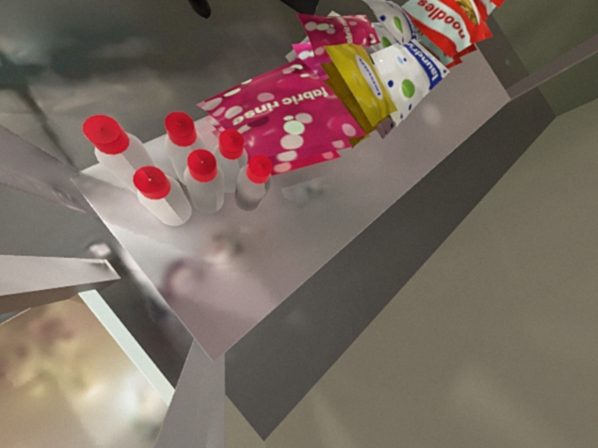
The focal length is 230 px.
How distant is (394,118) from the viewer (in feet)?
1.608

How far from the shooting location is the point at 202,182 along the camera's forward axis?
0.268 meters

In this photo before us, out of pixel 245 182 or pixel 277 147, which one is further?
pixel 277 147

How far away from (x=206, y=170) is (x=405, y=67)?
438 mm

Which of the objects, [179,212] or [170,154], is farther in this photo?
[179,212]

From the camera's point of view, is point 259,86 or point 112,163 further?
point 259,86

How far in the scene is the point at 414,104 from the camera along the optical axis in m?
0.470

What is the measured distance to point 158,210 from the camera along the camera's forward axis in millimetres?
275

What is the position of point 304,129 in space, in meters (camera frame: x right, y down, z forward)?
(0.009, -0.153, 0.370)

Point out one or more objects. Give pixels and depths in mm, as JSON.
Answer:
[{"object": "pink sachets", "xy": [308, 102], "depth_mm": 384}, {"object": "small capped white bottle", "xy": [202, 174], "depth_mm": 249}, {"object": "small white bottles", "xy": [233, 155], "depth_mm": 293}]

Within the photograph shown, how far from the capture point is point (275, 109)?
0.359m

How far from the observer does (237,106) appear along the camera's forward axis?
0.352 m

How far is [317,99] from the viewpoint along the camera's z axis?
1.288 ft

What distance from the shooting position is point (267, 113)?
1.165ft

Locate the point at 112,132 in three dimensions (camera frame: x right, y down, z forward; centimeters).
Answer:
(-18.0, -8.9, 22.3)

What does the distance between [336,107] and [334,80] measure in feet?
0.227

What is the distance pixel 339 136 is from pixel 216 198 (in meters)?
0.235

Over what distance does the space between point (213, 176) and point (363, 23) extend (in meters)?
0.439
